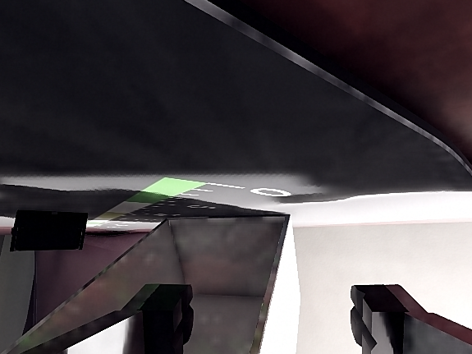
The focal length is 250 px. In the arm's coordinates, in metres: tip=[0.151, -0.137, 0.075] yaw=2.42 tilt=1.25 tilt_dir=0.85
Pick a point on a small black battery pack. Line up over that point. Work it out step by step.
Small black battery pack: pixel (29, 222)
Going straight down, the gripper lands at: (269, 201)
Gap right in the picture ≈ -0.118 m
Gap up in the picture ≈ -0.029 m
Picture right, in the arm's axes = (cos(yaw), sin(yaw)) = (cos(2.42), sin(2.42)) = (-0.751, 0.661)
Picture up, in the arm's axes = (-sin(yaw), cos(yaw)) = (-0.661, -0.751)
Move = gap right · picture right + gap up · picture up = -0.118 · (-0.751, 0.661) + (-0.029) · (-0.661, -0.751) = (0.108, -0.056) m
New position = tip + move = (0.151, -0.137) + (0.108, -0.056) = (0.259, -0.193) m
Distance to move = √(0.108² + (-0.056)²) = 0.122 m
Lined up before moving (within 0.02 m)? 0.122 ≥ 0.02, so no
